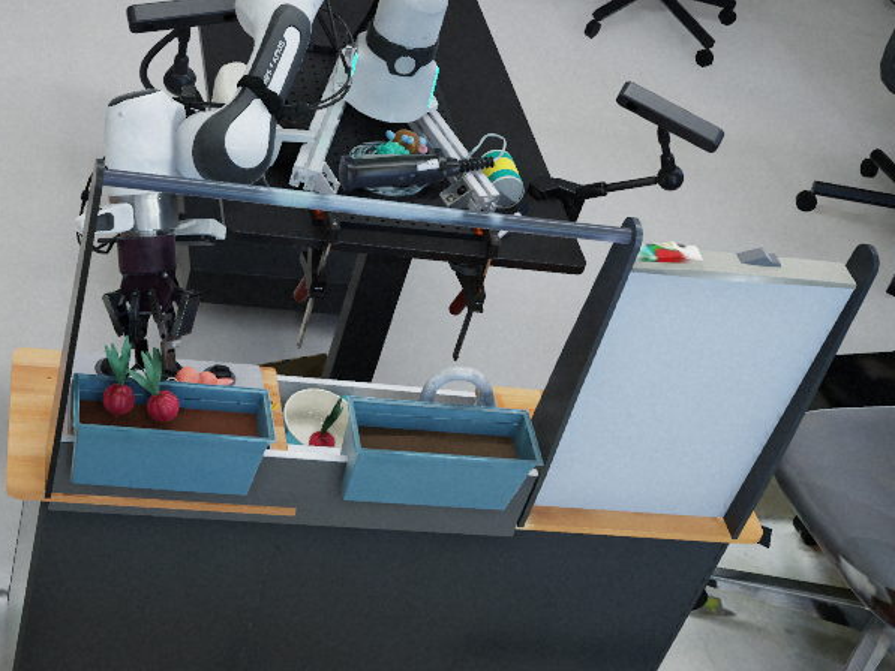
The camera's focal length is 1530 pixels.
> Along its longest axis, how long is the teal planter seen at (480, 457) in m? Roughly is fine. Just the number.
0.3
> Please tell me the depth of the red radish seen at (156, 405) as seen from the camera. Measure in m. Roughly is fine. Just the number.
2.0
> Does the teal planter seen at (480, 457) stretch wider than 0.08 m?
Yes
> how far the teal planter seen at (480, 457) from the red radish seen at (156, 405)
Measure in m. Roughly is fine. Just the number.
0.4
